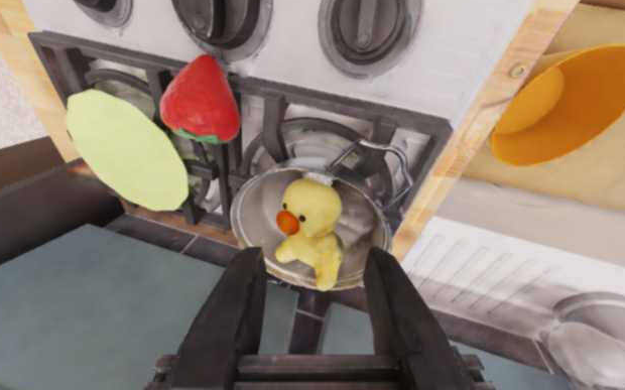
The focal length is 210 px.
distance camera point [444, 125]
Answer in metres. Round it. Leave out the unit. -> 0.12
distance camera the red strawberry located at [194, 89]
Answer in metres. Round it. Leave out the unit. -> 0.10
distance camera the yellow stuffed duck located at [320, 202]
Answer in metres. Round it. Leave out the unit. -> 0.11
distance camera the yellow green plate located at [90, 119]
Answer in metres. Round it. Leave out the unit. -> 0.15
distance camera point [163, 268]
Answer in metres. Round it. Leave out the unit. -> 0.18
distance camera point [295, 186]
Answer in metres. Round it. Leave out the unit. -> 0.12
Which sits further from the lens, point [455, 10] or point [245, 287]? -> point [455, 10]
Next, the distance between the yellow stuffed duck located at [320, 202] and the red strawberry located at [194, 89]. Answer in metres. Round it. Leave out the unit. -> 0.08
